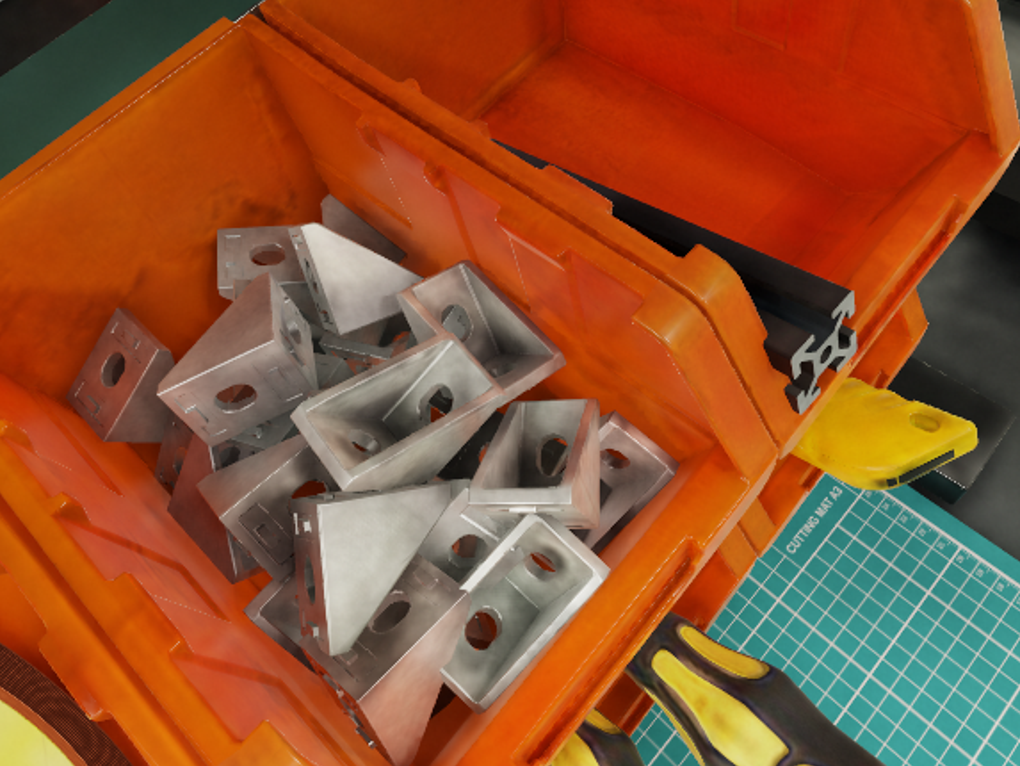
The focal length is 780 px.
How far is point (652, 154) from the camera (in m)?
0.25
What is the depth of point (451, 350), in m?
0.17
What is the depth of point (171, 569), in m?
0.16
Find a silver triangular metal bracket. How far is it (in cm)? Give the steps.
Position in the image: (401, 453)
Edge pixels: (322, 463), (492, 378)
Size in pixels = √((492 - 322)² + (463 - 378)²) = 190 px
Real size ≈ 3.8 cm
Distance = focal length × real size / size in pixels = 780 × 3.8 / 190 = 15.6 cm
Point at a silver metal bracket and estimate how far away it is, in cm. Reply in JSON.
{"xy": [510, 490], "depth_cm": 14.3}
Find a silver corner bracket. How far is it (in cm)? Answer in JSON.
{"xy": [331, 540], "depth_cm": 14.6}
